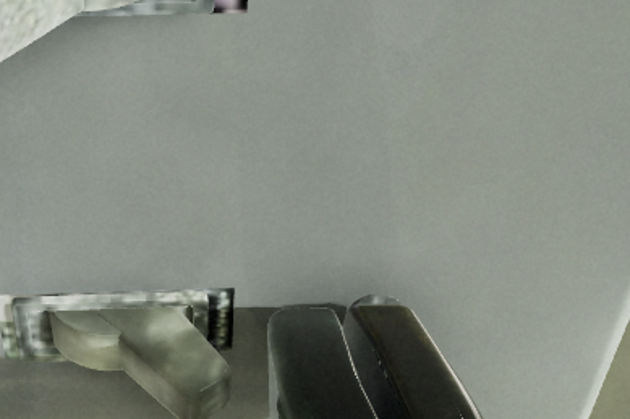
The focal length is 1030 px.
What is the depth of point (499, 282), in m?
0.116
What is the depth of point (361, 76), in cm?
9.7
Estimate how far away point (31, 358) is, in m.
0.119
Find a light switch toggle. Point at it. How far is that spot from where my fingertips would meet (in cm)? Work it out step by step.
Where the fingertips would meet: at (342, 390), depth ≈ 11.6 cm
Light switch toggle: at (94, 337), depth ≈ 11.3 cm
Ahead = object depth - fingertip depth = 11.3 - 11.6 = -0.3 cm
Right of the fingertips ≈ -2.8 cm
Down from the fingertips ≈ -0.6 cm
Total distance = √(ahead² + right² + down²) = √((-0.3)² + (-2.8)² + (-0.6)²) = 2.9 cm
